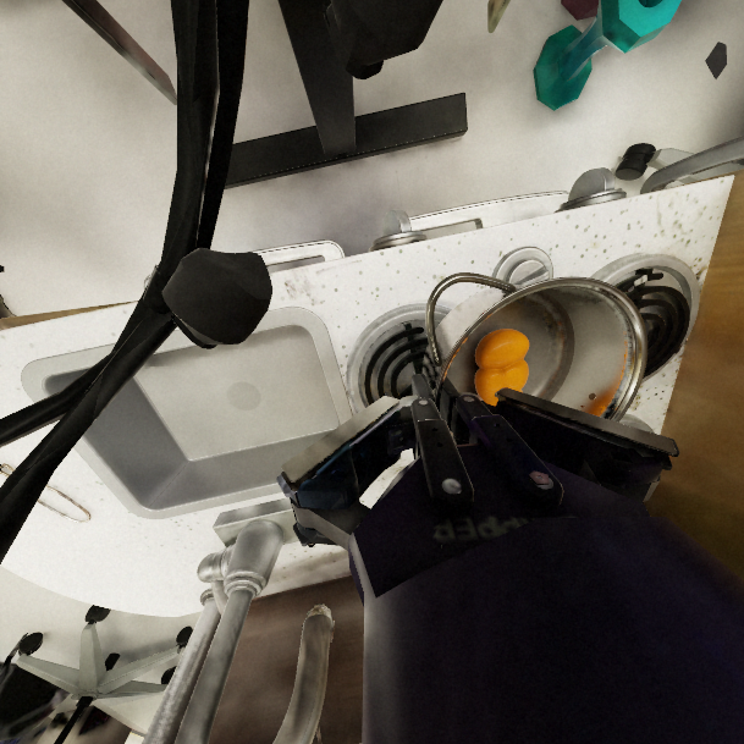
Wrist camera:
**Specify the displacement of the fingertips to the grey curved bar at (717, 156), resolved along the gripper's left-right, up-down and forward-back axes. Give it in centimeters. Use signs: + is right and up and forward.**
[29.3, 16.7, 14.0]

